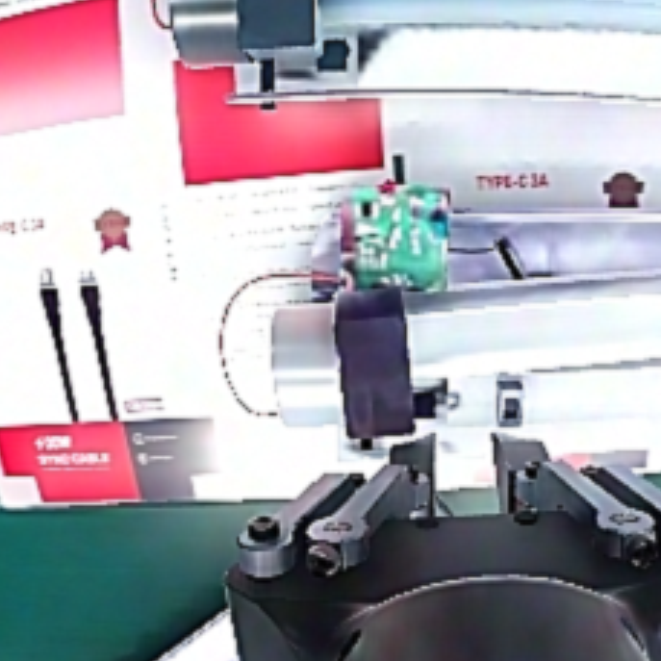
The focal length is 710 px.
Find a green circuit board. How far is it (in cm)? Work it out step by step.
Position in the image: (373, 246)
Edge pixels: (341, 236), (446, 236)
Size in pixels = 446 - 341 = 105 px
True size ~ 4.1 cm
Depth = focal length * true size / size in pixels = 710 * 4.1 / 105 = 27.7 cm
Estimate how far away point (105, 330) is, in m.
0.314
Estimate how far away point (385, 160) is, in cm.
29.6
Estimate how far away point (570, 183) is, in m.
0.302
